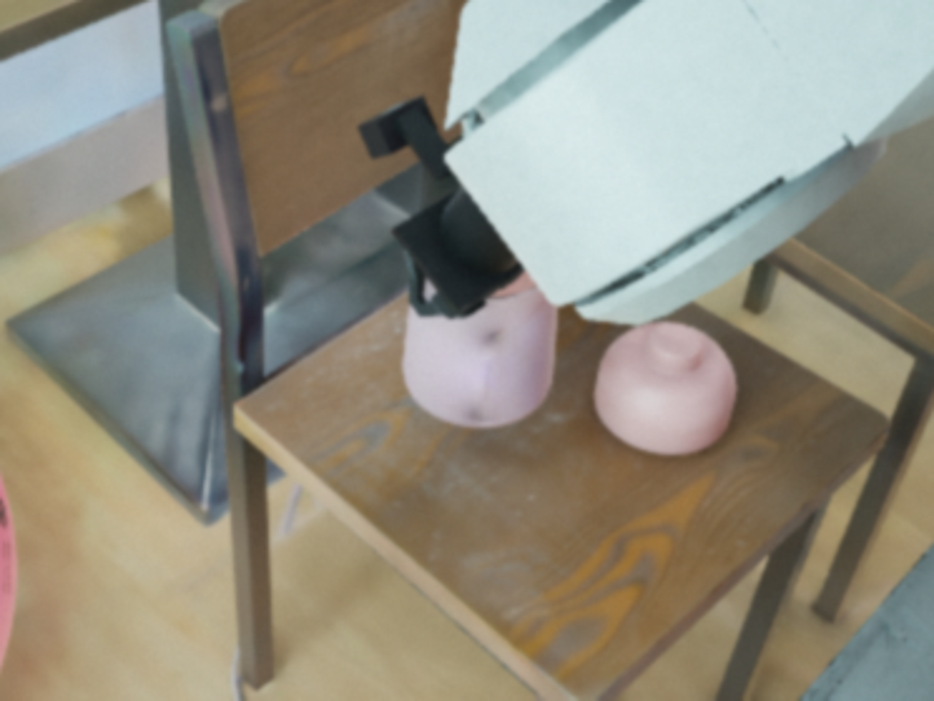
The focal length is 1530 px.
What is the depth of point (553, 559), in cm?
111.1
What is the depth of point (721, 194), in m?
0.385
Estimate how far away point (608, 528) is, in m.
1.132
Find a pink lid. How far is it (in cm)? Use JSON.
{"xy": [671, 395], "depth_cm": 115.9}
